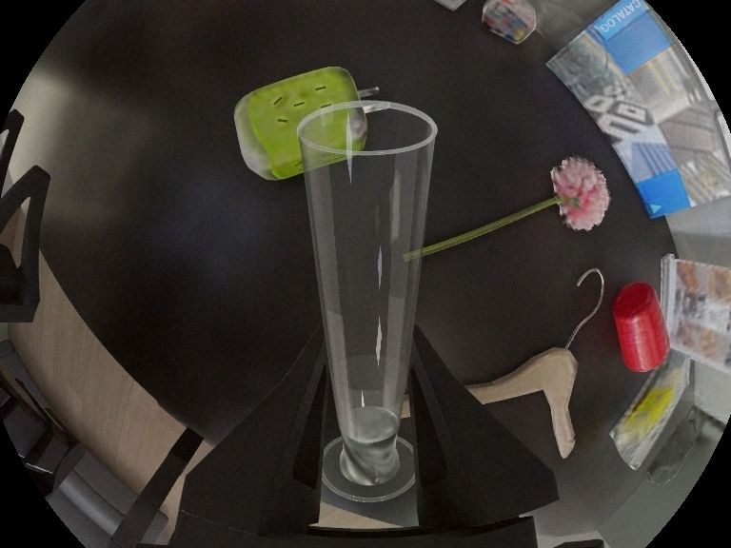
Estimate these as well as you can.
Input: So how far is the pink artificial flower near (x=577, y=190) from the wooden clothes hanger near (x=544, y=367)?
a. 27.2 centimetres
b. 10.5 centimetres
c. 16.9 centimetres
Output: c
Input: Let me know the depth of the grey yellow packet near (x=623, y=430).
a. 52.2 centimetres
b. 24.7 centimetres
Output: b
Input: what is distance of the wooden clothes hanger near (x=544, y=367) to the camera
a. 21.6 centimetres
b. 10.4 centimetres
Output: a
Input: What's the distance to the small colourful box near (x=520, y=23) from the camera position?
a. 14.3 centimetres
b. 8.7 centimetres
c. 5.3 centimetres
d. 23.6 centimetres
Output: a
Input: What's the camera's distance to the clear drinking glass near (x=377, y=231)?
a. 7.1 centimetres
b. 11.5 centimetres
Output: a
